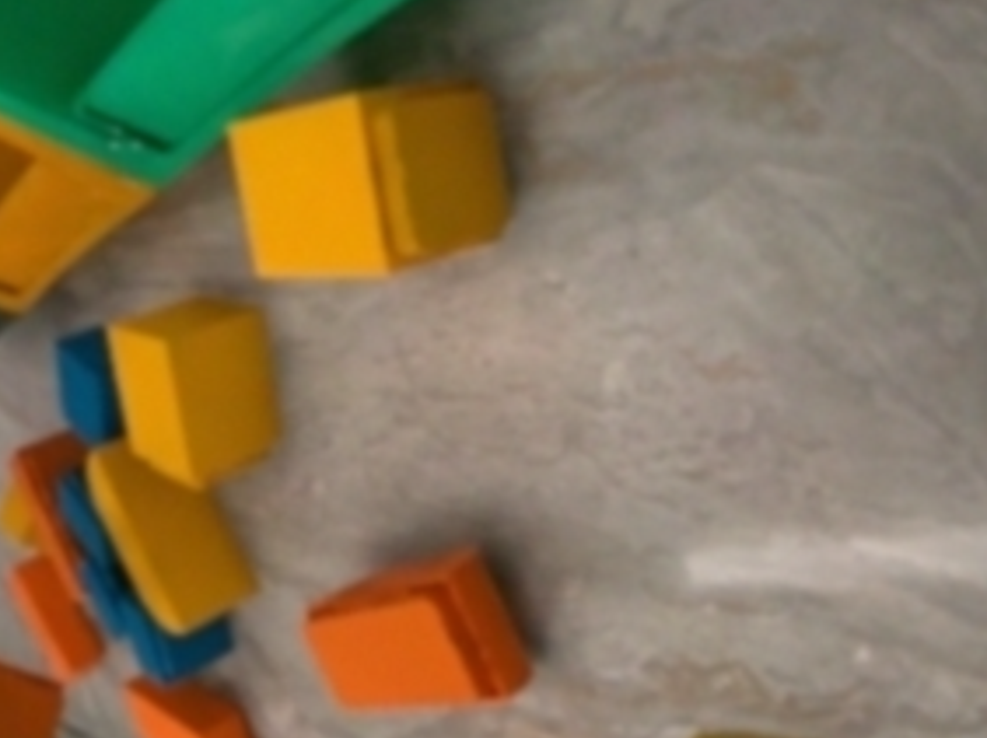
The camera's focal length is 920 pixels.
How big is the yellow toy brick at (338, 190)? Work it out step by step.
True span ~ 5.0 cm
Edge pixels: (245, 209), (499, 158)
Apparent span = sqrt((499 - 245)**2 + (209 - 158)**2) = 259 px
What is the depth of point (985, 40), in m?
0.098
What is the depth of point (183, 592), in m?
0.281
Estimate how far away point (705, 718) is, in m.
0.175
